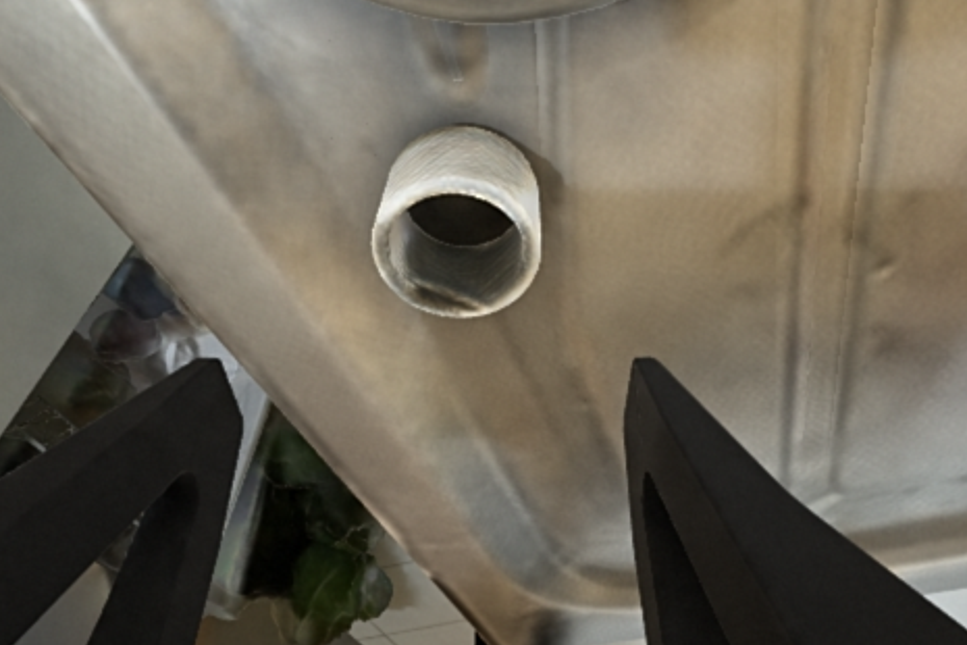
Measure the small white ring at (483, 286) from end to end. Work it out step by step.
Physical size: about 3.4 cm
Edge pixels: (456, 127), (456, 315)
Apparent size = 315 - 127 = 188 px
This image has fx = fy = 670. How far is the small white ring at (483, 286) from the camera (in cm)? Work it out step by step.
Depth = focal length * physical size / apparent size = 670 * 3.4 / 188 = 12.1 cm
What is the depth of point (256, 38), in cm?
11.5
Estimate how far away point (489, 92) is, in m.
0.120
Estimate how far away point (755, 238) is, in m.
0.138
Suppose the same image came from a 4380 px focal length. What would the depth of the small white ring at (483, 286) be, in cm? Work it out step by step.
Depth = focal length * physical size / apparent size = 4380 * 3.4 / 188 = 79.2 cm
